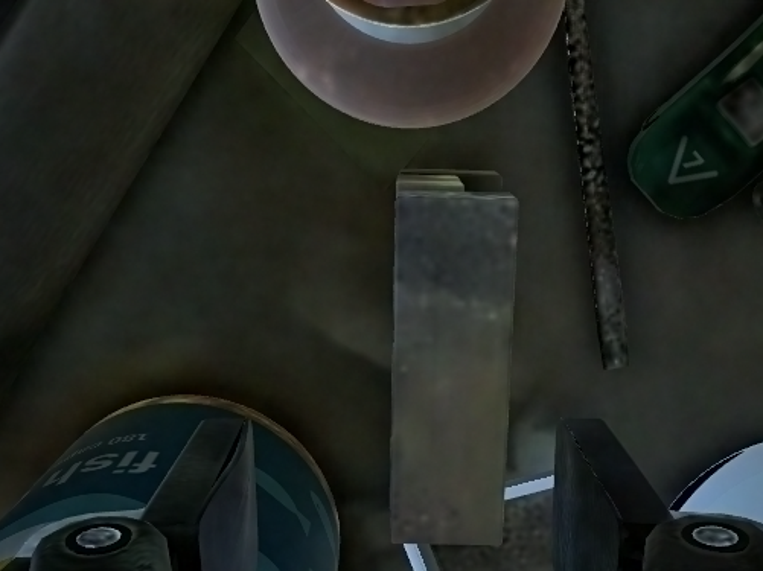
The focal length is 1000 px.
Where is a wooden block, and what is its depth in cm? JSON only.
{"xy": [445, 320], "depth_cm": 20.5}
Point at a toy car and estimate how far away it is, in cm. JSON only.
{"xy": [730, 116], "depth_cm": 23.4}
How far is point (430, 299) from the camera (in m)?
0.204
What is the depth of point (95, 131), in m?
0.213
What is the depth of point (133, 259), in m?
0.257
